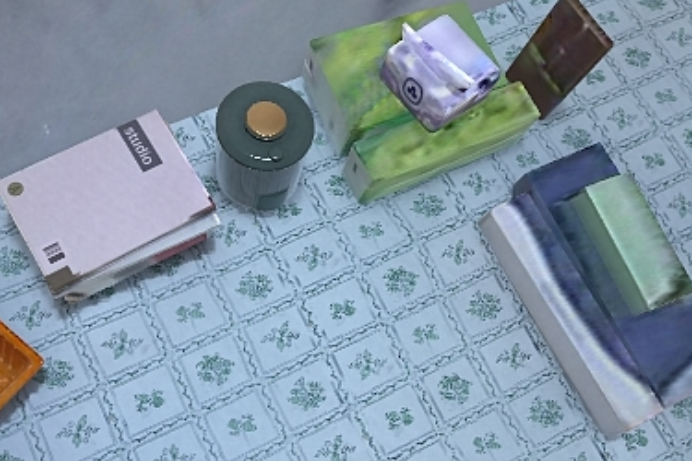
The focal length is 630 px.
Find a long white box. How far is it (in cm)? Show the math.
Pixel: (580, 347)
Edge pixels: (500, 203), (635, 427)
Span in pixels = sqrt((635 - 500)^2 + (427 - 203)^2) = 262 px
Real span: about 35.8 cm
Depth = focal length * real span / span in pixels = 630 * 35.8 / 262 = 86.1 cm
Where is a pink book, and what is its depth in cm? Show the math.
Pixel: (95, 185)
Edge pixels: (24, 237), (184, 156)
Span in pixels = sqrt((184 - 24)^2 + (237 - 156)^2) = 179 px
Real span: about 23.2 cm
Depth = focal length * real span / span in pixels = 630 * 23.2 / 179 = 81.7 cm
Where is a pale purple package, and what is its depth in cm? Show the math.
Pixel: (430, 87)
Edge pixels: (402, 34), (470, 108)
Span in pixels = sqrt((470 - 402)^2 + (108 - 34)^2) = 100 px
Real span: about 14.1 cm
Depth = focal length * real span / span in pixels = 630 * 14.1 / 100 = 88.8 cm
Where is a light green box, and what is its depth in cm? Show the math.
Pixel: (639, 233)
Edge pixels: (599, 182), (665, 304)
Span in pixels = sqrt((665 - 599)^2 + (304 - 182)^2) = 139 px
Real span: about 19.1 cm
Depth = focal length * real span / span in pixels = 630 * 19.1 / 139 = 86.6 cm
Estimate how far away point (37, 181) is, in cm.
81.8
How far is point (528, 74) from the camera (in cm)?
100.7
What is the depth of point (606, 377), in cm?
86.4
